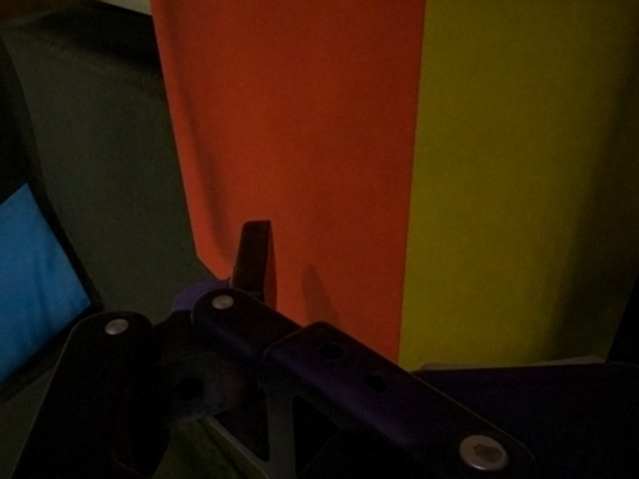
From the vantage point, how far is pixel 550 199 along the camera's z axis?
9.9 cm

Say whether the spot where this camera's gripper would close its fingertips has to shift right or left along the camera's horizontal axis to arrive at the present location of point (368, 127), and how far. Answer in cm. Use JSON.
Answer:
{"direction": "left", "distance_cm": 2.0}

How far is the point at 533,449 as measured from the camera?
83 millimetres

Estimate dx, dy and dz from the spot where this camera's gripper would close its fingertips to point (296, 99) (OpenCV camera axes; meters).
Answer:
(-0.036, -0.029, -0.025)

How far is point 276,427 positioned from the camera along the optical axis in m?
0.102

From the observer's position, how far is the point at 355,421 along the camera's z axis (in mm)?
83

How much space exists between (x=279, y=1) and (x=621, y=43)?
0.078 meters

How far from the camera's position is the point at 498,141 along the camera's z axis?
0.336 ft

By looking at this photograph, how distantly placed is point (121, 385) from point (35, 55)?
2.879ft

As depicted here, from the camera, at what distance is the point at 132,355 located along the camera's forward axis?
10.3 cm

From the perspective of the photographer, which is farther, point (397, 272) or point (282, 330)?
point (397, 272)

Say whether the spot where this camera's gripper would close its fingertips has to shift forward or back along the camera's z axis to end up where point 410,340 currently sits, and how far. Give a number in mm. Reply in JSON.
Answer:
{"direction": "back", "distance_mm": 24}

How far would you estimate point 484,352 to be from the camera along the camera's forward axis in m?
0.127

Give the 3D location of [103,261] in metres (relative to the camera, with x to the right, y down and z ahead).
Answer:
(-0.333, 0.035, 0.958)

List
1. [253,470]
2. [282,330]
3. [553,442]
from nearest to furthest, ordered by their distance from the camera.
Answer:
[553,442]
[282,330]
[253,470]

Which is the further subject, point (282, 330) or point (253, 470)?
point (253, 470)

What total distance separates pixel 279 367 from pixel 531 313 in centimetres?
4.9

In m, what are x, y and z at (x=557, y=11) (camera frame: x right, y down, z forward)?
(0.033, -0.031, 0.085)

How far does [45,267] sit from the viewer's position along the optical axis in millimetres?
1003

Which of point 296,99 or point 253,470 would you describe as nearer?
point 296,99

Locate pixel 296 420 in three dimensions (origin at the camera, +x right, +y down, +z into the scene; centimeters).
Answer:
(-0.4, 2.8, 9.7)

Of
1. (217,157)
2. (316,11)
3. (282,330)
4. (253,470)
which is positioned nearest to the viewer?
(282,330)

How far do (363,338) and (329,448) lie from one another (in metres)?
0.083

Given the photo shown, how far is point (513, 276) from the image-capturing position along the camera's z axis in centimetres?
11.2

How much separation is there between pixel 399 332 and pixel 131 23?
0.751 m

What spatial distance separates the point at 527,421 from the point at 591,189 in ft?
0.123

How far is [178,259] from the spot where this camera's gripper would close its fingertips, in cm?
55.7
